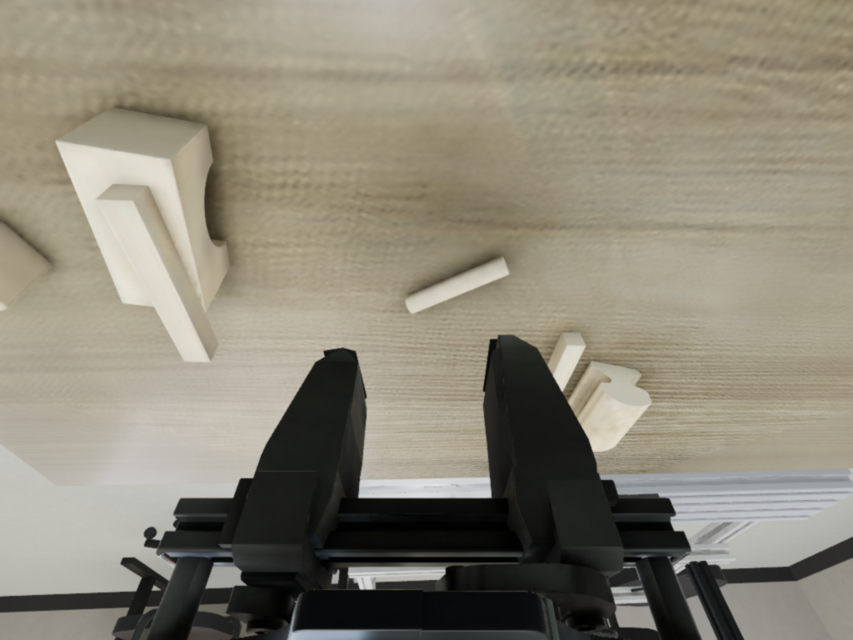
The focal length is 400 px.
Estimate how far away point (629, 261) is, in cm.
18.4
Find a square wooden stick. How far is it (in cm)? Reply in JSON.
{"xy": [149, 237], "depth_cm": 12.0}
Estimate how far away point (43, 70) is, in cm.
12.4
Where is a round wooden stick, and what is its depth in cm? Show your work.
Position in the image: (490, 267)
Opposite edges: (406, 305), (506, 265)
Apparent size = sqrt((506 - 406)^2 + (305 - 265)^2) = 108 px
True size ≈ 4.9 cm
Distance = focal length * true size / apparent size = 400 * 4.9 / 108 = 18.1 cm
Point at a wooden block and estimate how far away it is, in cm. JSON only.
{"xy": [601, 398], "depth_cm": 21.8}
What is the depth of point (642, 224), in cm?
17.1
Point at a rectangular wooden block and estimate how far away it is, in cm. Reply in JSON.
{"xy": [141, 138], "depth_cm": 12.0}
